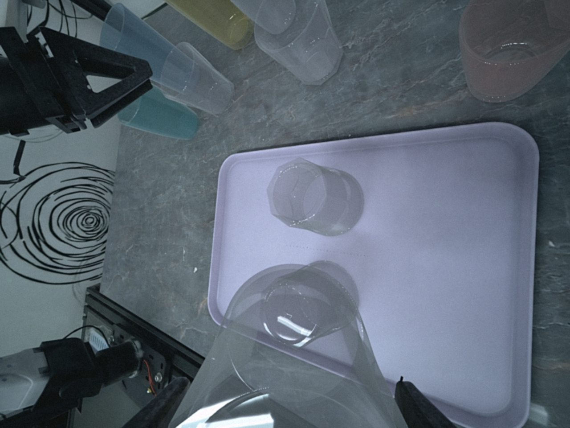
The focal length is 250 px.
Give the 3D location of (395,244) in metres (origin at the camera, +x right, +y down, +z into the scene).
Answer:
(0.119, 0.033, 0.269)

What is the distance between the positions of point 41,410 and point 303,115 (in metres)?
0.91

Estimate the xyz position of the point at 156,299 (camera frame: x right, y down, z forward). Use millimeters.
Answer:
(-261, 174, 505)

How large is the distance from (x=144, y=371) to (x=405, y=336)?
0.48 m

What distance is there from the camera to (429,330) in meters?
0.25

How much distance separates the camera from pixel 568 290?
0.655 feet

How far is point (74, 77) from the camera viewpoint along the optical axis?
0.21 m

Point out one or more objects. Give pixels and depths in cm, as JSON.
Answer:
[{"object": "clear glass", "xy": [180, 75], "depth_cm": 40.8}]

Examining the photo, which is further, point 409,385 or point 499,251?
point 499,251

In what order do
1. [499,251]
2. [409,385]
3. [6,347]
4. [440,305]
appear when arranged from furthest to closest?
[6,347]
[440,305]
[499,251]
[409,385]

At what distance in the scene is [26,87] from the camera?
0.19m

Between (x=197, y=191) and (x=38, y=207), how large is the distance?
0.44 m

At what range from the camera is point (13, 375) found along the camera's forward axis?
0.33m

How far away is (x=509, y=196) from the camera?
8.70 inches

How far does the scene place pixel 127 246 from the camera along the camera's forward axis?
0.59 meters

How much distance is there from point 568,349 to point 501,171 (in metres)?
0.15

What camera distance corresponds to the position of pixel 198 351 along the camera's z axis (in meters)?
0.43

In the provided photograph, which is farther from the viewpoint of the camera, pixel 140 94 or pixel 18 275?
pixel 18 275
